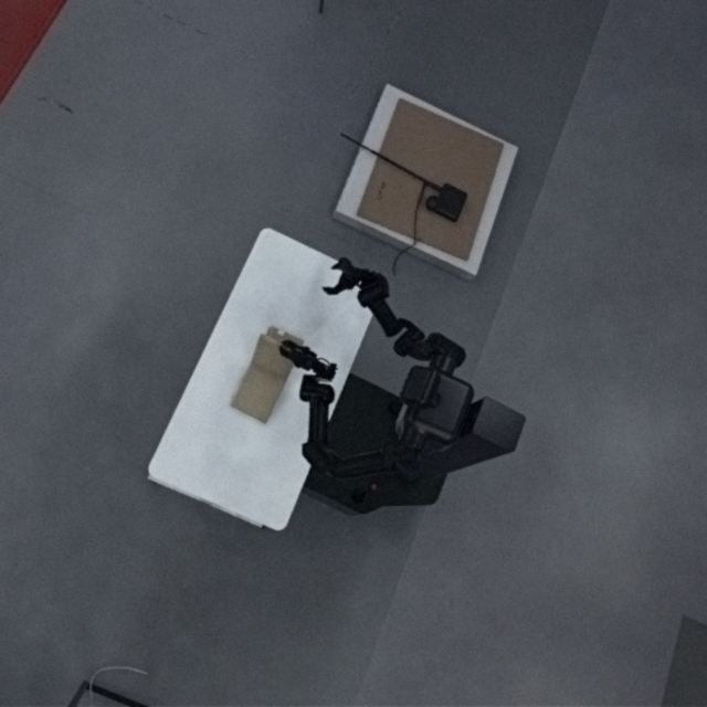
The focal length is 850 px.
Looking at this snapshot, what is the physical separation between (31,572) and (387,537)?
1.710 m

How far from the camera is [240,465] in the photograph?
11.364 ft

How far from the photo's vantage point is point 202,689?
12.976ft

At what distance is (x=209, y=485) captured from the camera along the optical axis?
3412mm

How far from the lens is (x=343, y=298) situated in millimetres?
3765

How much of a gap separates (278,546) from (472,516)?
3.408 ft

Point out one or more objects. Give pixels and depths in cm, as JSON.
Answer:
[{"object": "white box", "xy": [365, 165], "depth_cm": 474.5}, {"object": "long brown towel", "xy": [263, 375], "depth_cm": 353.3}, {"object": "brown board", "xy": [386, 202], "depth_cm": 470.8}]

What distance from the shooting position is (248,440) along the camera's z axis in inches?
137.71

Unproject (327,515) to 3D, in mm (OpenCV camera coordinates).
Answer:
(-131, 819, 4301)

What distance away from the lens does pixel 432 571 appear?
4.360m

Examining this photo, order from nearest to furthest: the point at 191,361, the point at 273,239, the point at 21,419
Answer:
1. the point at 273,239
2. the point at 21,419
3. the point at 191,361

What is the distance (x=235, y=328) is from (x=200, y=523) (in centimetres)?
110.2

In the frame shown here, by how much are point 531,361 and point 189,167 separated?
7.137 ft

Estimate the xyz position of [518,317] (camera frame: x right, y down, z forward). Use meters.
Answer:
(0.942, -0.205, 4.850)

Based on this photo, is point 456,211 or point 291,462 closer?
point 291,462

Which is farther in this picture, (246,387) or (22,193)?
(22,193)

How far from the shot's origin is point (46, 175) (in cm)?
438.5

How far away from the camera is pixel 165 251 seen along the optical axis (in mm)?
4438
